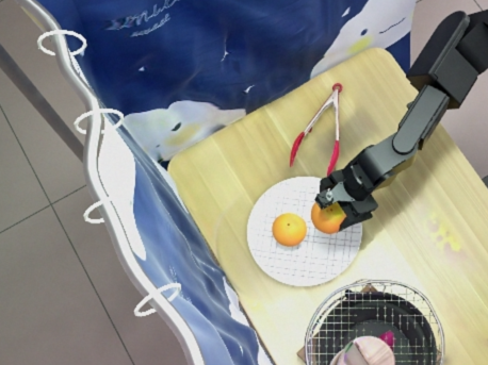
Q1. how far apart the orange located at (289, 236) and the wooden teapot lid located at (372, 359)
[1] 0.4 metres
[2] 0.8 metres
[3] 0.2 metres
[4] 0.1 metres
A1. [1] 0.4 metres

Q2. The orange located at (289, 236) less wide than 0.1 metres?
[1] Yes
[2] No
A2. [1] Yes

Q3. Nearer to camera: the wooden teapot lid located at (372, 359), or the orange located at (289, 236)?
[1] the orange
[2] the wooden teapot lid
A3. [2] the wooden teapot lid

